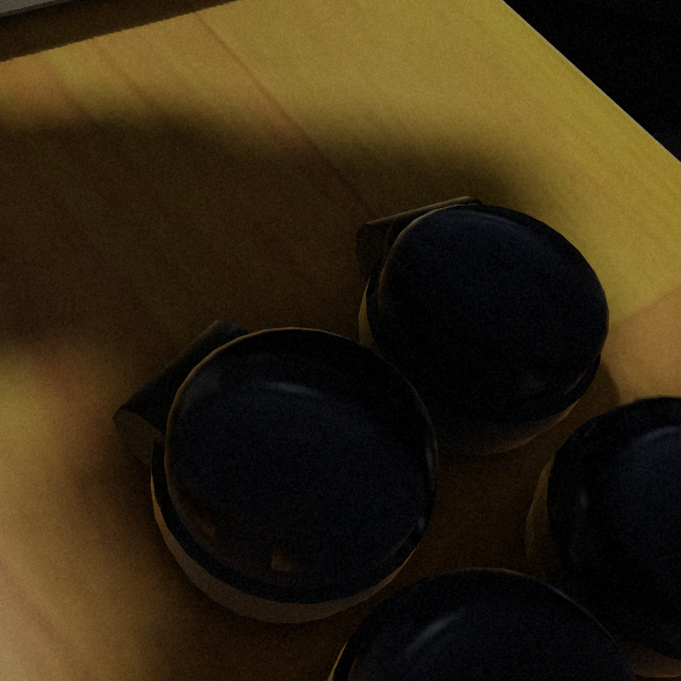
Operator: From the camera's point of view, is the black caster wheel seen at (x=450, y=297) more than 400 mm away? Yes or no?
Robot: no
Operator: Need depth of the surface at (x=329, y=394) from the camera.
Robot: 139 mm
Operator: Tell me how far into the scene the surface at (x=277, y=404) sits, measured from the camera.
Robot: 137 mm
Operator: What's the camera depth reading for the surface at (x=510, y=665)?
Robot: 120 mm
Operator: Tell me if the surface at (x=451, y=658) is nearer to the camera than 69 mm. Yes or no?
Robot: no
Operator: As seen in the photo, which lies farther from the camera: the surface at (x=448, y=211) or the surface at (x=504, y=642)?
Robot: the surface at (x=448, y=211)
